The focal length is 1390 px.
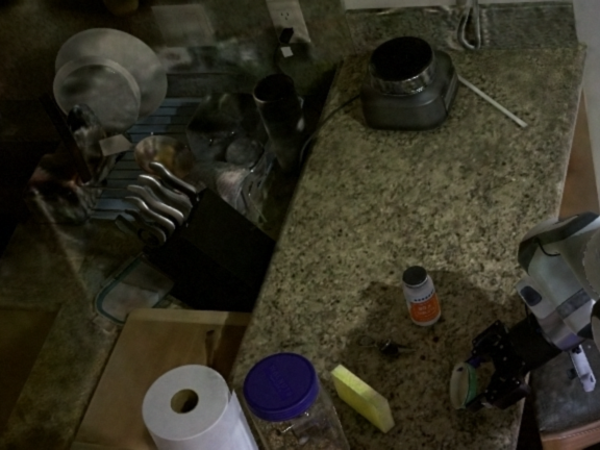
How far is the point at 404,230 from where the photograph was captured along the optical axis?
98.45 inches

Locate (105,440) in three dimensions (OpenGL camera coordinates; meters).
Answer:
(-0.343, -0.380, -2.459)

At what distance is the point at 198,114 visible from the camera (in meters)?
2.889

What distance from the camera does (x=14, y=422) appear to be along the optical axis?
2566mm

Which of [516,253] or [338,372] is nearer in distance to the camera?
[338,372]

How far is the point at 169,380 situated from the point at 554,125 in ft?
3.182

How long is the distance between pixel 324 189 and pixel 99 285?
19.66 inches

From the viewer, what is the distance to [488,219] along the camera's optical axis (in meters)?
2.469

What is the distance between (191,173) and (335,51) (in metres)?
0.404

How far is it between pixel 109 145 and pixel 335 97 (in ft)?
1.517

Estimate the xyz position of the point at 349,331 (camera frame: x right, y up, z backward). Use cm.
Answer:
(8.4, -18.1, -236.8)

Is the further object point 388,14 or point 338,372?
point 388,14

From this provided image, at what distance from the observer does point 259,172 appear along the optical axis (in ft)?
9.228

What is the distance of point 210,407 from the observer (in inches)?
77.19

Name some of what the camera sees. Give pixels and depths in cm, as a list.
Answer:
- yellow sponge (347,386): 220.7 cm
- thin white stick (488,99): 268.0 cm
- knife (185,186): 251.9 cm
- dark grey kitchen appliance (403,78): 261.2 cm

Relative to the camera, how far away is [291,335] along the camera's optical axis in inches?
94.28

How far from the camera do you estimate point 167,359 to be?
8.381 feet

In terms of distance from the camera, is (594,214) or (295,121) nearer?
(594,214)
